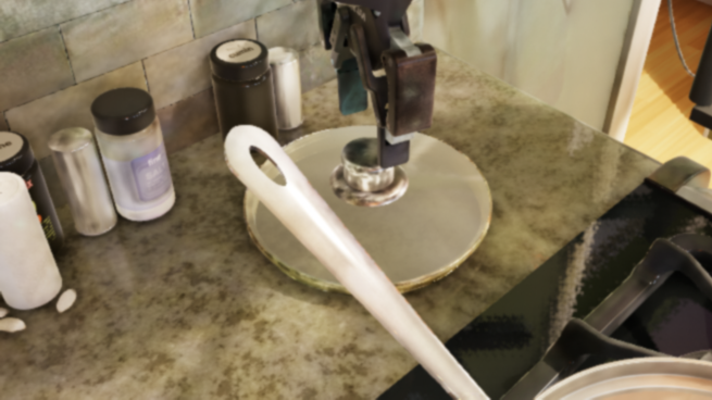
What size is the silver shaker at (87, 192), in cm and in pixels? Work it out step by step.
Physical size ≈ 8.5 cm
Edge pixels: (66, 128), (101, 233)
Size in the image = √((101 - 66)² + (233 - 128)²) = 111 px
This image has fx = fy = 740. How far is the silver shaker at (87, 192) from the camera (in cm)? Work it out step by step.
Distance = focal length · physical size / size in the image = 740 · 8.5 / 111 = 56.7 cm
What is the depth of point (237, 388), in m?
0.456
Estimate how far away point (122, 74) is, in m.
0.564
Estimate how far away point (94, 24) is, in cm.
52.9
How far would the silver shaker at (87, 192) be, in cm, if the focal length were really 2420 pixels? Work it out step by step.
Distance = focal length · physical size / size in the image = 2420 · 8.5 / 111 = 185.3 cm
